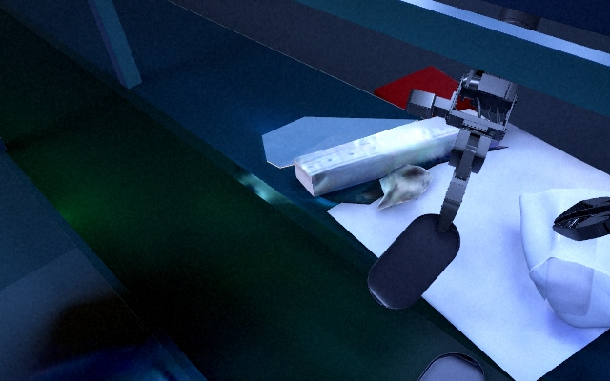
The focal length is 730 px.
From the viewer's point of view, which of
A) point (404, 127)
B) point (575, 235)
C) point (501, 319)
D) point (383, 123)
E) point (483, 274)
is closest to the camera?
point (575, 235)

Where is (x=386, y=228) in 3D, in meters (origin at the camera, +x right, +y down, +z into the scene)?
(0.159, 0.074, 1.421)

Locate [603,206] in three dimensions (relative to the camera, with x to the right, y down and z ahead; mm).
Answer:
(453, 24, 1101)

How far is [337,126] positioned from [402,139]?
0.769 ft

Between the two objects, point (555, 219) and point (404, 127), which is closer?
point (555, 219)

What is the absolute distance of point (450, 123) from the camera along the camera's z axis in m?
1.253

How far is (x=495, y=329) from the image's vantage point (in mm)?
1182

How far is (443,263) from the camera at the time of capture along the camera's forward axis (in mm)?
1173

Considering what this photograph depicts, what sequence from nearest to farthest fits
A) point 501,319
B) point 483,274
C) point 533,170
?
point 501,319, point 483,274, point 533,170

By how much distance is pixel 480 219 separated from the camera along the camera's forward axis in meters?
1.390

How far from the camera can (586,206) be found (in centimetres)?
113.3

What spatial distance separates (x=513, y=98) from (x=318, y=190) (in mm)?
468

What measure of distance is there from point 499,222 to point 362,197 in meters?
0.285

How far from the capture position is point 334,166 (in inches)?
59.53

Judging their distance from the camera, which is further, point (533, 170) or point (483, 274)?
point (533, 170)

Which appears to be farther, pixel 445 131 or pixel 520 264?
pixel 445 131

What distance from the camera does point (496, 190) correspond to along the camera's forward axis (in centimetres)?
144.8

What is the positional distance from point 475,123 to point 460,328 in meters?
0.340

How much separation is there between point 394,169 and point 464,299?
385 mm

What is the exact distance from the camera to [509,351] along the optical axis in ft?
3.746

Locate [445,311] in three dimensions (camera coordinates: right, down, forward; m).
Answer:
(0.238, 0.205, 1.229)

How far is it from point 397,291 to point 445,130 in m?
0.503

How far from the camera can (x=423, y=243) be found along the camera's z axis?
3.887 feet
